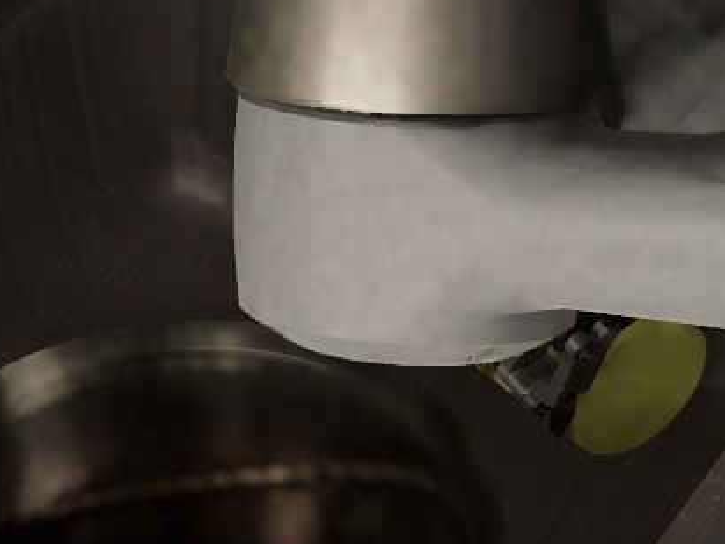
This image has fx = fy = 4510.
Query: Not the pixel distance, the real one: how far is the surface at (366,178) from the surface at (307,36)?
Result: 3.8 cm
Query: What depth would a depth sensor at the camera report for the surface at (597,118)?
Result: 113.7 cm
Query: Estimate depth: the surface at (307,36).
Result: 111.0 cm
